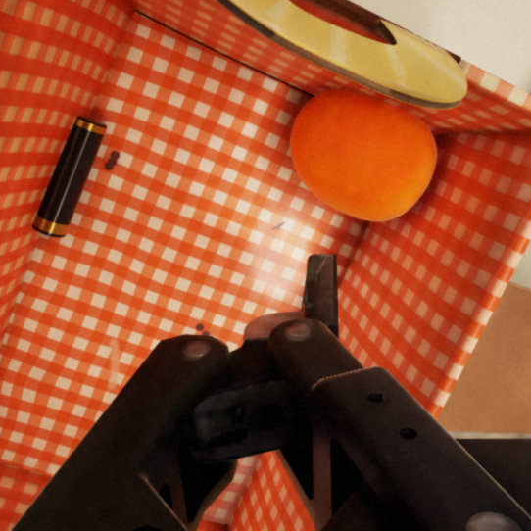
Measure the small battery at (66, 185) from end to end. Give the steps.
Actual size ≈ 5.0 cm
Opposite edges: (46, 236), (93, 118)
Size in pixels = sqrt((93 - 46)^2 + (236 - 118)^2) = 127 px
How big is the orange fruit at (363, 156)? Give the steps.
Actual size ≈ 5.6 cm
Opposite edges: (292, 128), (428, 183)
Size in pixels = sqrt((428 - 292)^2 + (183 - 128)^2) = 147 px
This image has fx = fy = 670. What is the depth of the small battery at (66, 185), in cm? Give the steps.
Distance = focal length * actual size / size in pixels = 670 * 5.0 / 127 = 26.4 cm
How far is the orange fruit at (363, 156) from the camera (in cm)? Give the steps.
Distance = focal length * actual size / size in pixels = 670 * 5.6 / 147 = 25.5 cm
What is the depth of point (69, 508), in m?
0.083
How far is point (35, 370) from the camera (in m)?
0.297
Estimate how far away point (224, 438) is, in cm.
11.4
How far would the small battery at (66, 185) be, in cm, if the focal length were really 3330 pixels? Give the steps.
Distance = focal length * actual size / size in pixels = 3330 * 5.0 / 127 = 131.1 cm
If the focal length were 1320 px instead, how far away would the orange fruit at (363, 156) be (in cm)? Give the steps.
Distance = focal length * actual size / size in pixels = 1320 * 5.6 / 147 = 50.3 cm
